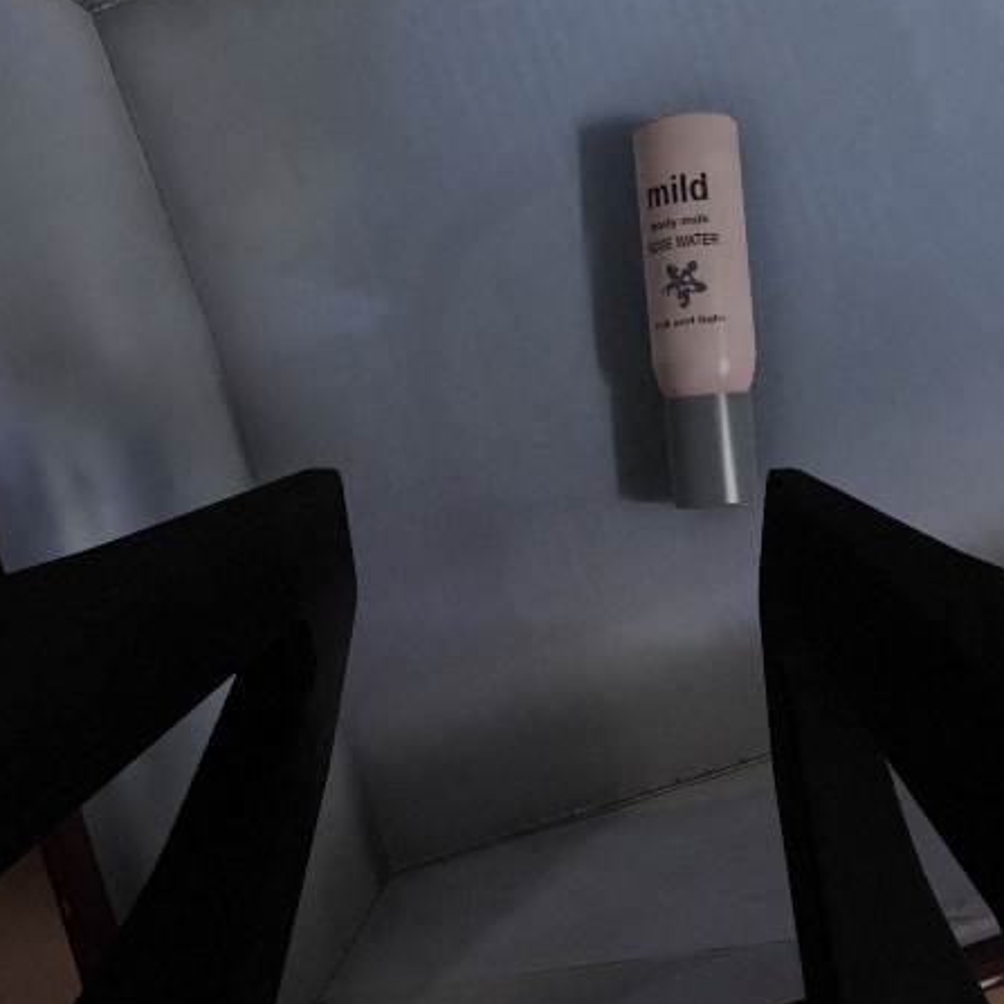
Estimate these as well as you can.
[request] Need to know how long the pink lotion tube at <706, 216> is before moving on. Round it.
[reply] 0.05 meters
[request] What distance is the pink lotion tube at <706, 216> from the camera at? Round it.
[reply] 0.20 meters
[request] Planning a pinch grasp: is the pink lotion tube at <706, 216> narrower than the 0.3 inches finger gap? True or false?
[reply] false
